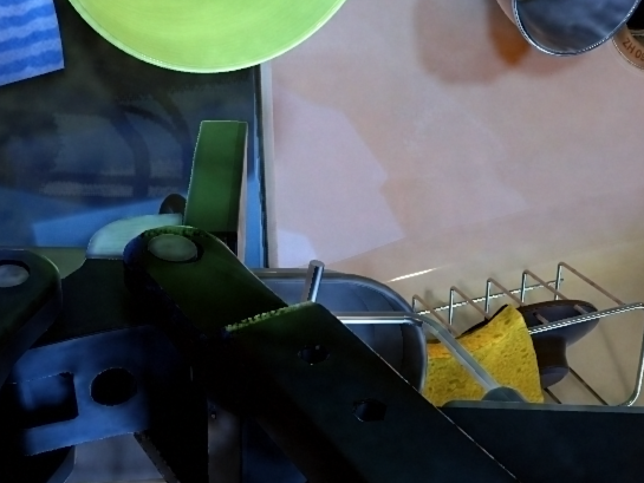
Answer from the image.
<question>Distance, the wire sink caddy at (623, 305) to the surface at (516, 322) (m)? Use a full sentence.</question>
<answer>A string stretched from the wire sink caddy at (623, 305) to the surface at (516, 322) would measure 0.075 m.</answer>
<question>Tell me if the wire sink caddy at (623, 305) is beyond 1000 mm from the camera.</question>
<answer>No</answer>
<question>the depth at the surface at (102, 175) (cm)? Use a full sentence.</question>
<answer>In this image, the depth of the surface at (102, 175) is roughly 32.0 cm.</answer>
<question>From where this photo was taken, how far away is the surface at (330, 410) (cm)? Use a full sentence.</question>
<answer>The surface at (330, 410) appears at a camera distance of 8.7 cm.</answer>
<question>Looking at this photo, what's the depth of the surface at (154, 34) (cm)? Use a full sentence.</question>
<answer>The camera sees the surface at (154, 34) at a depth of 23.6 cm.</answer>
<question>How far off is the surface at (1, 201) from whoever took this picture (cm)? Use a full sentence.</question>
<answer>From the lens, the surface at (1, 201) is about 31.0 cm away.</answer>
